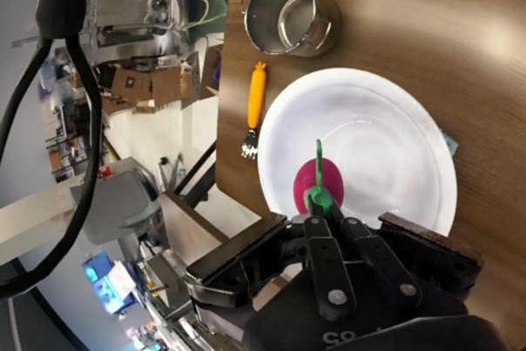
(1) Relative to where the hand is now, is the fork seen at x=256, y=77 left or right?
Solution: left
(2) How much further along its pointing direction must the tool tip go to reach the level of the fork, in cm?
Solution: 21.2cm
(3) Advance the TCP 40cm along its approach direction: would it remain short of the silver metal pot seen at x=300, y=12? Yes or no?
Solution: no
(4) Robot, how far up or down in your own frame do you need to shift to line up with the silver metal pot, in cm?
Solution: up by 18.6cm
